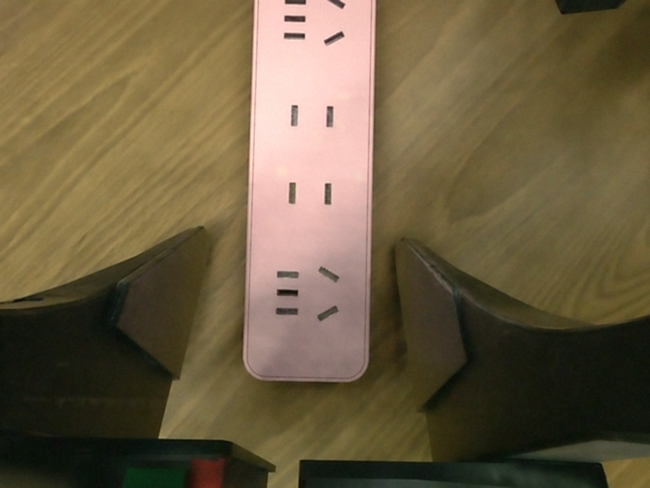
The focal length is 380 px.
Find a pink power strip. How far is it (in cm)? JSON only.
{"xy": [325, 46], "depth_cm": 13.6}
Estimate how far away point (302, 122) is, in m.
0.135
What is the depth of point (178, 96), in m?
0.163
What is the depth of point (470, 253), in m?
0.162
